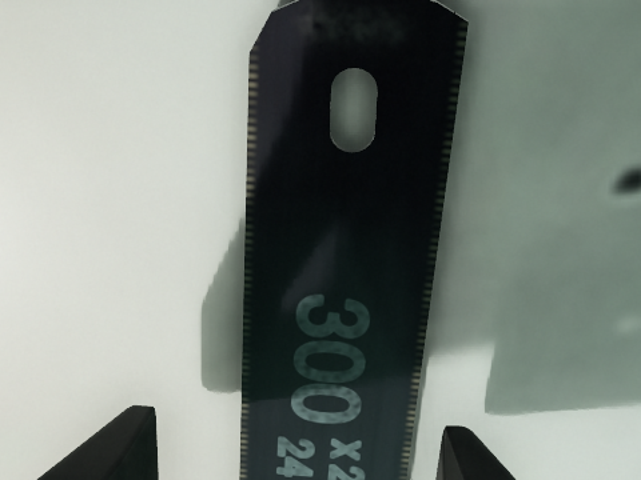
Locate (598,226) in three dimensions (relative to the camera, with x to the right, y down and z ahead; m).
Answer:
(0.033, -0.002, 0.111)

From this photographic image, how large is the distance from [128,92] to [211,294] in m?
0.028

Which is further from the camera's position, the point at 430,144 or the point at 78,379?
the point at 78,379

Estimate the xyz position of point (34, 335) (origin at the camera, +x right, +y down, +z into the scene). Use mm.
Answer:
(-38, 13, 123)

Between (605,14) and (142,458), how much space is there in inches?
2.75

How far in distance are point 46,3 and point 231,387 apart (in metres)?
0.054

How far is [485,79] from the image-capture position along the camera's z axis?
10.3 cm

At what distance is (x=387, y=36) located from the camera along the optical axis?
10.0 cm

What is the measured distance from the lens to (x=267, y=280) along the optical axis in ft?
0.377

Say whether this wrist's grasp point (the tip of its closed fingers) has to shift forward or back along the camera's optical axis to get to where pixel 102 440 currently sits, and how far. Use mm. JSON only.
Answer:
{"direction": "back", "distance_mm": 17}

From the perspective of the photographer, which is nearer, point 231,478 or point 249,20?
point 249,20

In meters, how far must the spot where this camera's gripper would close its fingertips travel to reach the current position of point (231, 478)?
0.021

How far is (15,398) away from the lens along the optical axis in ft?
0.420

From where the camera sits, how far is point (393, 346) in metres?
0.119

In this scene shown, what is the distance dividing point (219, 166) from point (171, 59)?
0.54 inches

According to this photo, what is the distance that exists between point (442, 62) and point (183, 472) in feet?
0.228

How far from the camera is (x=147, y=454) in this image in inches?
4.27

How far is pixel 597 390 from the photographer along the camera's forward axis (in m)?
0.123

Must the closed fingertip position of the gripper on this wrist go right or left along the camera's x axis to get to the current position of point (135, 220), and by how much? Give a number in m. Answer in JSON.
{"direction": "left", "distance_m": 0.020}

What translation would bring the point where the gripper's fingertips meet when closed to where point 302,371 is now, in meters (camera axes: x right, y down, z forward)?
(0.001, -0.010, 0.006)

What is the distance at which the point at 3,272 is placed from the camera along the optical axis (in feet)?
0.388

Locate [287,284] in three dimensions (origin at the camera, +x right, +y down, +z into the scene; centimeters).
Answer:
(-0.4, 0.5, 11.5)

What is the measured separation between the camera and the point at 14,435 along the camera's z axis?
0.131 meters

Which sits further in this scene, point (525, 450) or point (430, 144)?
point (525, 450)

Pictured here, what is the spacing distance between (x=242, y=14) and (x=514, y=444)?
0.223 ft
